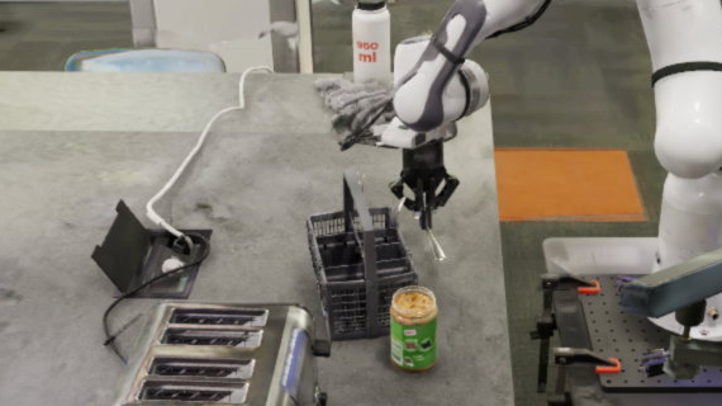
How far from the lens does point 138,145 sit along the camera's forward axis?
2.366 m

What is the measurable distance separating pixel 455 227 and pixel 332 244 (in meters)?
0.318

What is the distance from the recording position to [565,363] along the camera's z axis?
63.27 inches

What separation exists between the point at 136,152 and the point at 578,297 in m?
1.067

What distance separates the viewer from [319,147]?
2.329 m

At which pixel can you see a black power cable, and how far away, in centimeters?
(177, 248), 199.3 centimeters

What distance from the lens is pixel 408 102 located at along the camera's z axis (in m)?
1.675

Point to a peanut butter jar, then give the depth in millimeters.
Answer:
(416, 321), 1584 millimeters

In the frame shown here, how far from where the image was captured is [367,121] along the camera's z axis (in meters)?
2.391

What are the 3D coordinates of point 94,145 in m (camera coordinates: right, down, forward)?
(-0.605, -0.131, 2.372)

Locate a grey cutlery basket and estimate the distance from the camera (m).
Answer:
[376, 268], 1.724 m

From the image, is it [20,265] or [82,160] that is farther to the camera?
[82,160]

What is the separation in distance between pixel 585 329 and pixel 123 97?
1.399 meters

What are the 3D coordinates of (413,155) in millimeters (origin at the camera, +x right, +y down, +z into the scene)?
(94, -85, 1842)

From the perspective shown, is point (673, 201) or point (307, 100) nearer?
point (673, 201)

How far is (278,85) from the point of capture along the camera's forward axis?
2.648 meters

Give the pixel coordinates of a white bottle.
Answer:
(367,29)

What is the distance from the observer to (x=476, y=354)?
1675mm

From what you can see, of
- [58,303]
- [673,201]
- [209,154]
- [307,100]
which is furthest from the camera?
[307,100]

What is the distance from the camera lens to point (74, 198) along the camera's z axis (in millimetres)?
2162

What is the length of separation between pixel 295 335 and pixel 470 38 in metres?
0.529

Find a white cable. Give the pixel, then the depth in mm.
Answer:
[151, 216], 2023 mm
